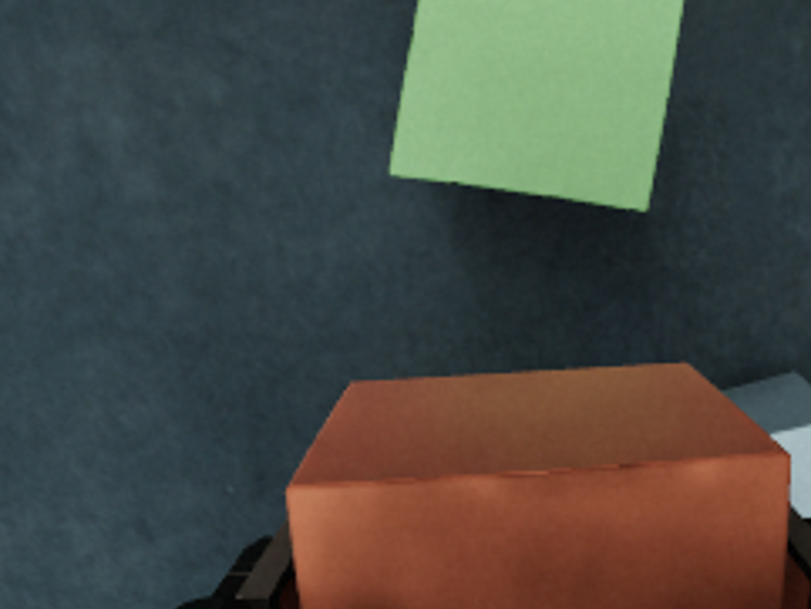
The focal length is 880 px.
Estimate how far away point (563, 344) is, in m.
0.38
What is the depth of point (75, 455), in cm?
39.3
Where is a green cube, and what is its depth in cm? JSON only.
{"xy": [503, 89], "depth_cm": 22.0}
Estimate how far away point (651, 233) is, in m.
0.37
